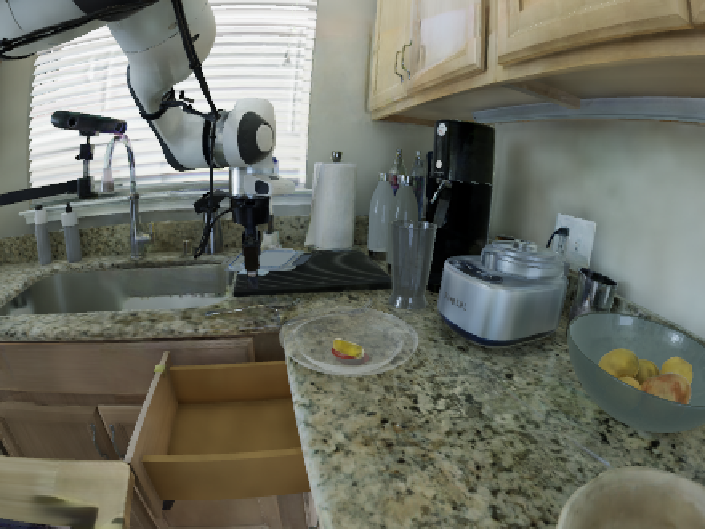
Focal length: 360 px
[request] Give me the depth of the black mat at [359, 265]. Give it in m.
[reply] 1.006 m
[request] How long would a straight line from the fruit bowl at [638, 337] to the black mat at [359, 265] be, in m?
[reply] 0.727 m
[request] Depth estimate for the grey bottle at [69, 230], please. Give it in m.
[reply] 0.986 m
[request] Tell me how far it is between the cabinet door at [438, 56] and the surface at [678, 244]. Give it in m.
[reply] 0.638 m
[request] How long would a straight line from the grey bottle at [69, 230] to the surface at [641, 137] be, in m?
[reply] 1.648 m
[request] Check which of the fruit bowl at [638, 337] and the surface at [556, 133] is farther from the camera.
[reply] the surface at [556, 133]
